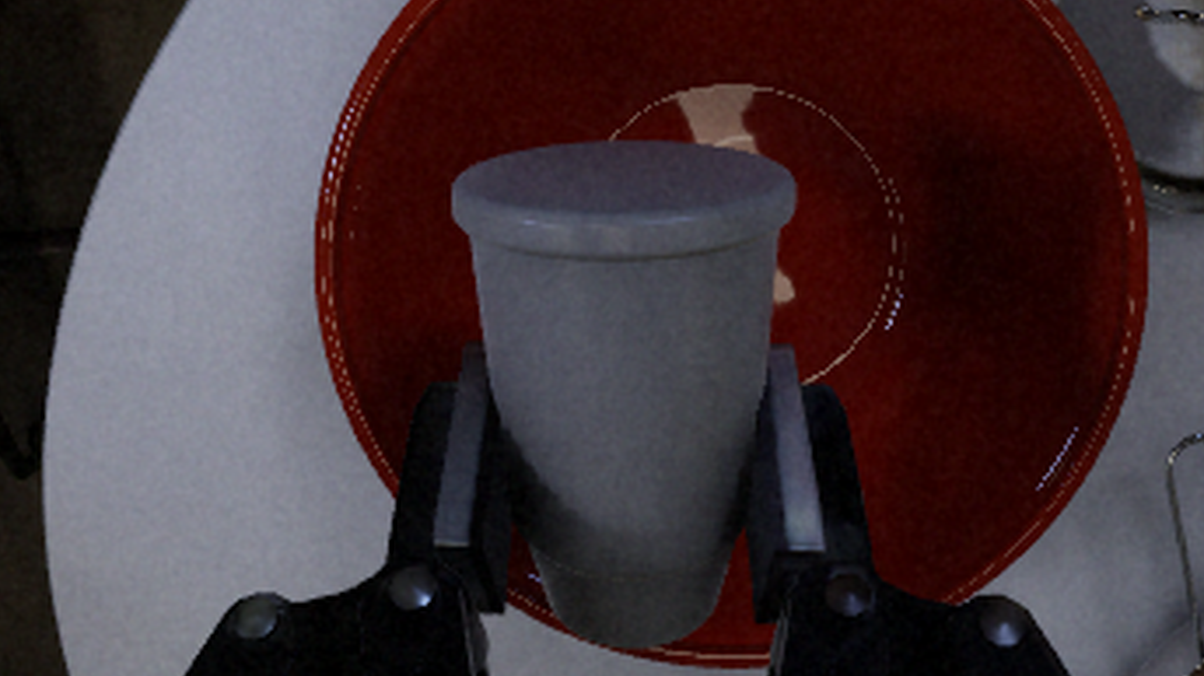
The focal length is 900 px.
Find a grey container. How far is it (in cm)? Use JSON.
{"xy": [596, 264], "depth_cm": 10.2}
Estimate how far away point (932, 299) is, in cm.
20.4
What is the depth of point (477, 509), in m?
0.110
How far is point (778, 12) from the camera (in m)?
0.186
